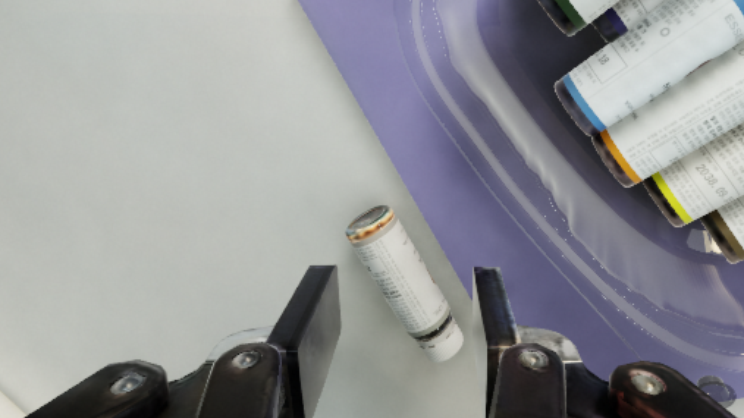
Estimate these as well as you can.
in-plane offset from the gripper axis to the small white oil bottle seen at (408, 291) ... 4 millimeters left, then 39 millimeters down.
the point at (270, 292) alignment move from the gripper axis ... 83 millimeters left, then 64 millimeters down.
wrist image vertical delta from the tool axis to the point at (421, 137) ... 30 millimeters up.
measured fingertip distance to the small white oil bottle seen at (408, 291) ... 81 millimeters.
